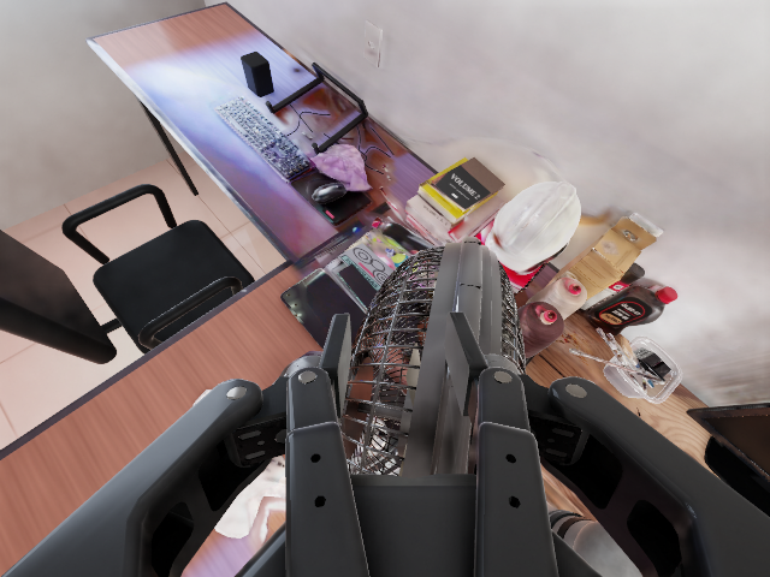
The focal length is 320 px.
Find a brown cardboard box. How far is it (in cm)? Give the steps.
Position in the image: (586, 268)
Edge pixels: (587, 247), (615, 281)
Span in pixels = √((615 - 587)² + (281 - 247)²) = 44 px
Real span ≈ 13.0 cm
Distance = focal length · real span / span in pixels = 320 · 13.0 / 44 = 94.5 cm
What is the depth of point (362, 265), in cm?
101.2
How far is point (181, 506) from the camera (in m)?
0.073
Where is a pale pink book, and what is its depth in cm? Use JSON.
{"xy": [443, 235], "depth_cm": 101.5}
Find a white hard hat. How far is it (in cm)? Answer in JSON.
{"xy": [546, 208], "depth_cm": 80.1}
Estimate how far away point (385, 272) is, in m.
1.010
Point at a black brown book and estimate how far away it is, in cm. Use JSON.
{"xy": [475, 182], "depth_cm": 106.1}
